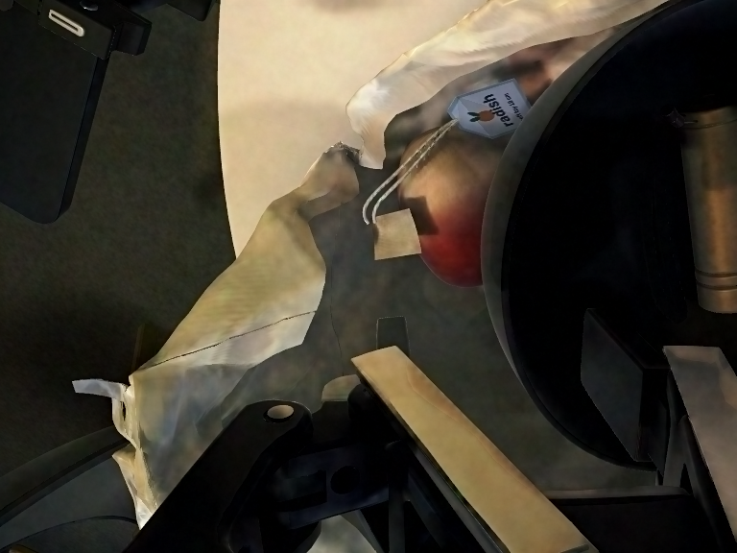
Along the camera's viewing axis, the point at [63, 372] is 1808 millimetres out.
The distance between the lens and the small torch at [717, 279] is 271 millimetres.
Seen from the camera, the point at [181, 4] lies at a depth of 374 millimetres.
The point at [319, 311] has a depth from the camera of 326 millimetres.
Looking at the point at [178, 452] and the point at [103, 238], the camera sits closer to the point at [178, 452].
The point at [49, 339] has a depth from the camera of 1742 millimetres.
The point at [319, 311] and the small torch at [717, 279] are 178 millimetres apart.
